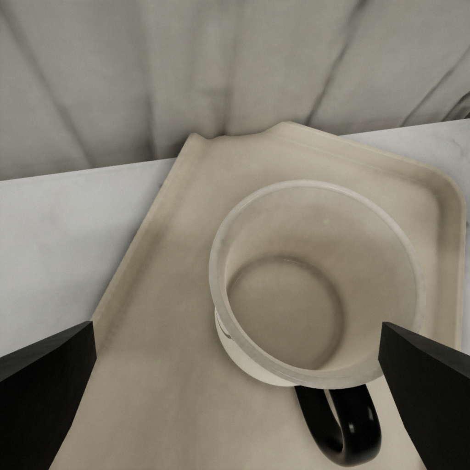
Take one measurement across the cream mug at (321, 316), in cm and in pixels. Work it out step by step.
True span ≈ 8.6 cm
Opposite edges: (256, 379), (405, 235)
Span in pixels = √((405 - 256)² + (379 - 235)²) = 207 px
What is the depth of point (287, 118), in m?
0.240
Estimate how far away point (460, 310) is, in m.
0.191
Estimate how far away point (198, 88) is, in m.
0.200
